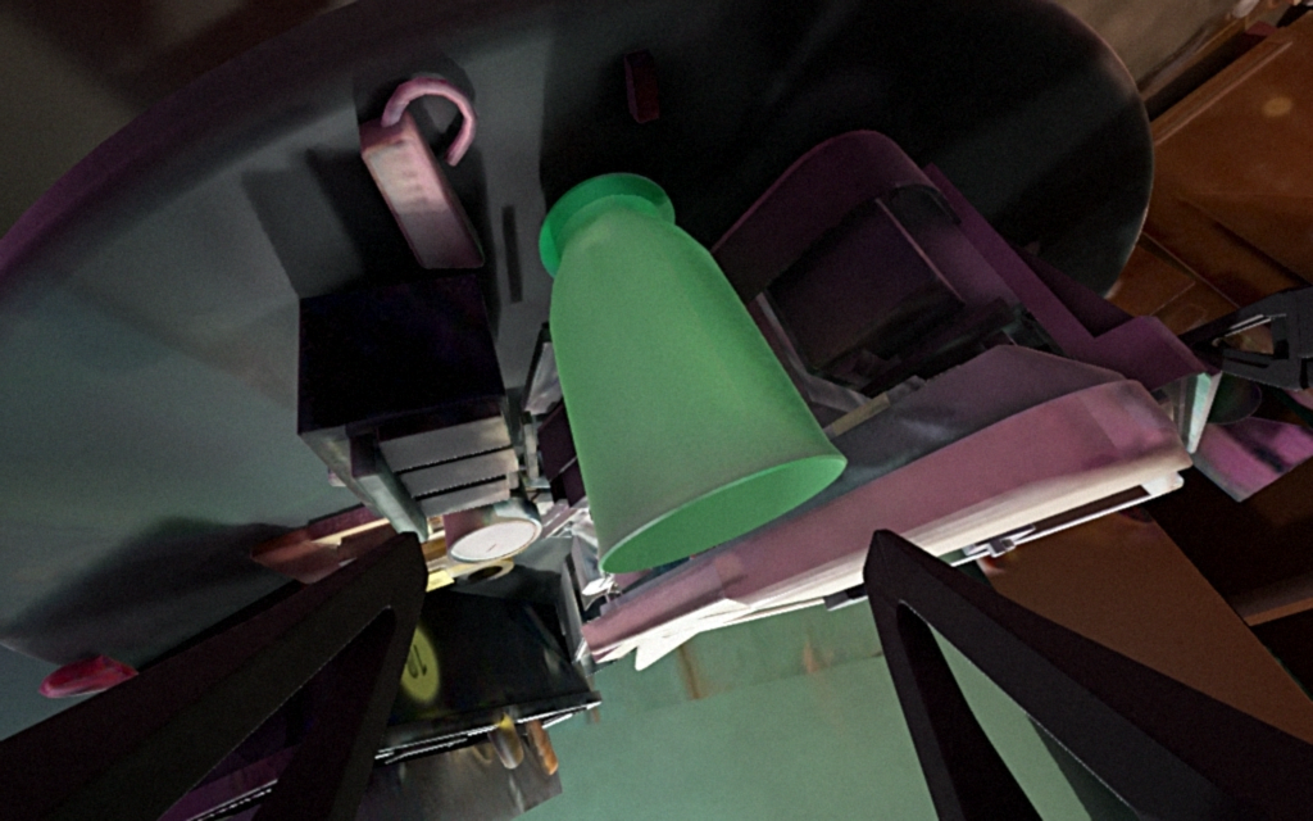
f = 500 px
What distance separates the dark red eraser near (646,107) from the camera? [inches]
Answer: The camera sees the dark red eraser near (646,107) at a depth of 6.2 in.
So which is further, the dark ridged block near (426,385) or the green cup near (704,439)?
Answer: As for the dark ridged block near (426,385) and the green cup near (704,439), the farther away is the dark ridged block.
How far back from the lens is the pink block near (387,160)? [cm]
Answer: The estimated depth of the pink block near (387,160) from the camera is 14.0 cm.
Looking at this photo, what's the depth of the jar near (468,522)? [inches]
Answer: The jar near (468,522) lies at roughly 10.9 in from the camera.
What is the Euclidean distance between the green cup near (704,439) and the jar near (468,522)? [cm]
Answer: The 3D distance between the green cup near (704,439) and the jar near (468,522) comes to 19.8 cm.
